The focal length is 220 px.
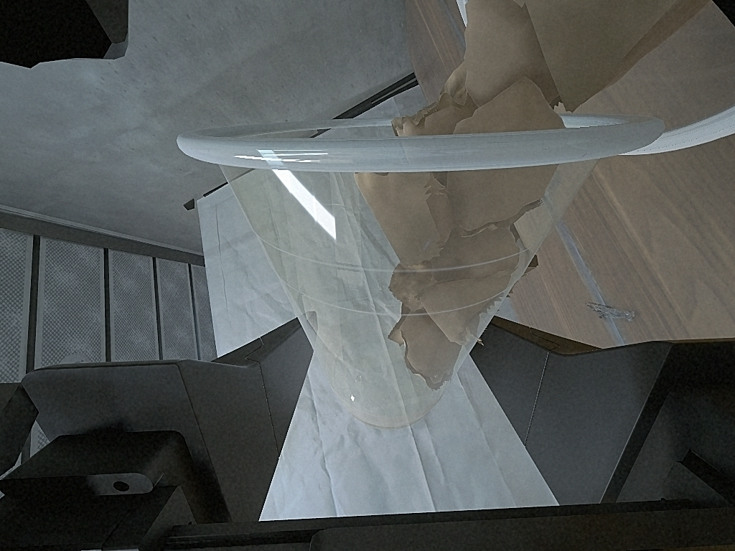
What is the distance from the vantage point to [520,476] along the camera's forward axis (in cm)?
46.5

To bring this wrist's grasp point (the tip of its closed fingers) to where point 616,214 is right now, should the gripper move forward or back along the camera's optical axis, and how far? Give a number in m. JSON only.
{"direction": "forward", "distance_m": 0.095}

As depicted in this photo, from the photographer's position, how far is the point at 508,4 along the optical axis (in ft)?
0.16

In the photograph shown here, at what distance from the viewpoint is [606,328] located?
26.4 centimetres

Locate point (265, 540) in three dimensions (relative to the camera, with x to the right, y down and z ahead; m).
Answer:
(-0.017, 0.043, 0.035)

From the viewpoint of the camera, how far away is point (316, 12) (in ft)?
1.78

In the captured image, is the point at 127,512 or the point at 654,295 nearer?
the point at 127,512

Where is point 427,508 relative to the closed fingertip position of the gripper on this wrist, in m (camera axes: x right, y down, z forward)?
(0.125, 0.500, 0.376)

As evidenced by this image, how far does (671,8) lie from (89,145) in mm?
1209

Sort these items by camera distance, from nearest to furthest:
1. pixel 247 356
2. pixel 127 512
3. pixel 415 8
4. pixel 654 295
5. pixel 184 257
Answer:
pixel 127 512 < pixel 247 356 < pixel 654 295 < pixel 415 8 < pixel 184 257

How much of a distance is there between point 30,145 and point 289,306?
0.92 metres

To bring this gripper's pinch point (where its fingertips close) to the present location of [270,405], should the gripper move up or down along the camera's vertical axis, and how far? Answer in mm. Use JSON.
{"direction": "down", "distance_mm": 17}

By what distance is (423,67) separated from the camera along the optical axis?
582mm

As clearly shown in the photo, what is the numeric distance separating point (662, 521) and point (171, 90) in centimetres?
100.5

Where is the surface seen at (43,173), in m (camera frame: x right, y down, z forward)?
(-1.107, -0.347, 0.746)

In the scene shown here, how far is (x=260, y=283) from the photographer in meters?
0.70

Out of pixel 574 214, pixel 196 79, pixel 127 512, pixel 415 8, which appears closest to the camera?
pixel 127 512

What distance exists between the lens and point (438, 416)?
514 millimetres

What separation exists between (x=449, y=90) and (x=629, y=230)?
0.25 meters

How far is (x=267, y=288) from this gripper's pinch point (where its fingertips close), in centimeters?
66.9

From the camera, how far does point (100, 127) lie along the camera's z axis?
0.66m

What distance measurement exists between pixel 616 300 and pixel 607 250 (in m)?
0.06

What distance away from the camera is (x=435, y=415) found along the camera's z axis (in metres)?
0.52

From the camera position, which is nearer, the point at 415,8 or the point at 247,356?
the point at 247,356

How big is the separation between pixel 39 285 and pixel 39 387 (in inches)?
57.08

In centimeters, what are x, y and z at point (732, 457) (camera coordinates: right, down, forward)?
(5.8, 2.9, 3.5)

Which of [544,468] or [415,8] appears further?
[415,8]
